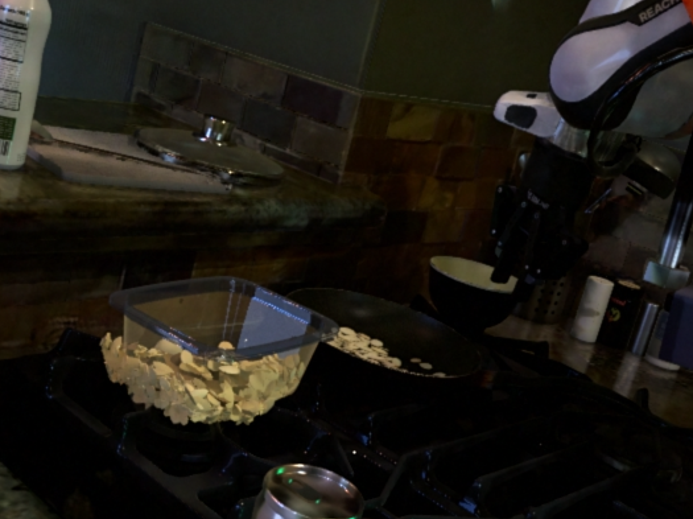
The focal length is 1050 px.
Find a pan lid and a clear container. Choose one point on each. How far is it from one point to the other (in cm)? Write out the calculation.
Pan lid: pixel (206, 149), depth ≈ 119.4 cm
Clear container: pixel (155, 321), depth ≈ 82.8 cm
Offset across the image ≈ 15.8 cm
Depth offset = 119.4 − 82.8 = 36.6 cm
Total distance = √(offset across the image² + depth offset²) = √(15.8² + 36.6²) = 39.9 cm
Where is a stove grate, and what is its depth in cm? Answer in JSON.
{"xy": [576, 460], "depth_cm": 98.9}
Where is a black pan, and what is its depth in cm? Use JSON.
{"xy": [347, 307], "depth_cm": 112.5}
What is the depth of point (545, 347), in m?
1.272
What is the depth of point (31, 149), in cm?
108.0
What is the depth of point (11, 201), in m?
0.904
